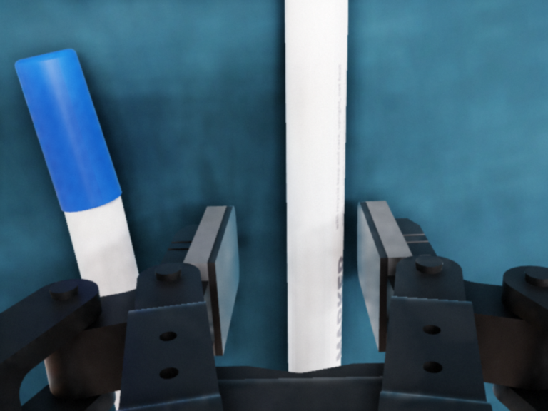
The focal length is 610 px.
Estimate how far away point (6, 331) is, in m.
0.100
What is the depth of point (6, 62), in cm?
15.5
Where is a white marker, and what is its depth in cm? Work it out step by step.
Pixel: (319, 22)
Opposite edges: (286, 186), (344, 186)
Apparent size = 344 - 286 = 58 px
Physical size ~ 1.4 cm
Distance = focal length * physical size / apparent size = 610 * 1.4 / 58 = 14.7 cm
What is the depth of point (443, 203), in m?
0.162
